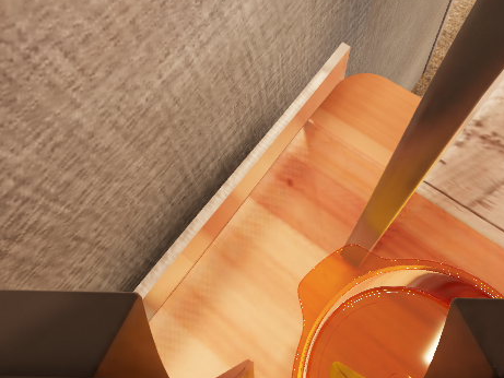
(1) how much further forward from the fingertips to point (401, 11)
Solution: 0.350 metres.
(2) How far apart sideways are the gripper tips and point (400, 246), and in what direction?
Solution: Right: 0.047 metres.
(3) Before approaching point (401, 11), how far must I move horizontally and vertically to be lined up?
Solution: Right: 0.110 metres, then up: 0.084 metres.
